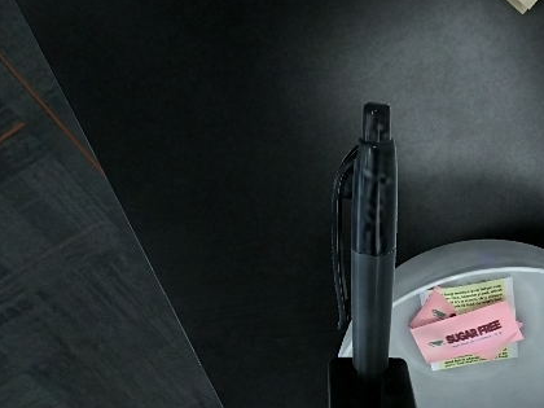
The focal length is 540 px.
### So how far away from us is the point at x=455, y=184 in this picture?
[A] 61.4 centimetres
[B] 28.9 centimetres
[B]

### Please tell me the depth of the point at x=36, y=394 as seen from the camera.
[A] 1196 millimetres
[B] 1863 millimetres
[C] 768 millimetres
[B]

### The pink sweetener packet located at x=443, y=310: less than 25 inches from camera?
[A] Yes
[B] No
[A]

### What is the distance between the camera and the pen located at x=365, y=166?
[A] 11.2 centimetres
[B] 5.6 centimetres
[A]

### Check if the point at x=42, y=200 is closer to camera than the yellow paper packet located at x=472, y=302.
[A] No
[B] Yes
[A]

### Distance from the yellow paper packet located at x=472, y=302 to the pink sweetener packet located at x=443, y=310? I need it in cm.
1.8 centimetres.

